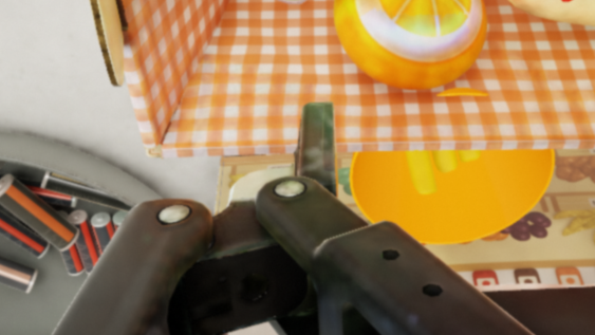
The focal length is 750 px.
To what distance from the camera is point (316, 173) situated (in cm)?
13.2

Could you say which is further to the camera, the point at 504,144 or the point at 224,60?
the point at 224,60

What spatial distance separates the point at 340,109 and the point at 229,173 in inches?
5.01

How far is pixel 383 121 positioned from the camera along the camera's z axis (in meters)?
0.262

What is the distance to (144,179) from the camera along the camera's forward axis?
15.89 inches

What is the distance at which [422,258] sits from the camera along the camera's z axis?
0.096 meters

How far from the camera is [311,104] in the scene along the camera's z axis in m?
0.160

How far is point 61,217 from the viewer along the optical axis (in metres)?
0.397

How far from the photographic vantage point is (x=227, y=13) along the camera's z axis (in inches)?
12.00

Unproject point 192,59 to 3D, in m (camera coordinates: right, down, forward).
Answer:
(-0.039, -0.040, 0.279)

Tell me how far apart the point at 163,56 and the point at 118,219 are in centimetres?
17.5

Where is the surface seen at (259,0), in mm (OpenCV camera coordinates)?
(-16, -69, 309)

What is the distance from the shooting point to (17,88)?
36.5cm

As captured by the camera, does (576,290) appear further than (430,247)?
No

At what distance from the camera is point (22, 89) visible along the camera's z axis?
0.365 meters

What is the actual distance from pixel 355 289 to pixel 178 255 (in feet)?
0.094

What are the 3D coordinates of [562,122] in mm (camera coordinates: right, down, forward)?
(92, -16, 260)

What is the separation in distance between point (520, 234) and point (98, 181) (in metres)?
0.198

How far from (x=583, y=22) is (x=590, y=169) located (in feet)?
0.371

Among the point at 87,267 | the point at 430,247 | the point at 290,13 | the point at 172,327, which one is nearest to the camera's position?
the point at 172,327

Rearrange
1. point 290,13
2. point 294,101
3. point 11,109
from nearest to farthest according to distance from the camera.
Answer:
point 294,101, point 290,13, point 11,109

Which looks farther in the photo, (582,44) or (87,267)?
(87,267)

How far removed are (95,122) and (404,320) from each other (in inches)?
12.43
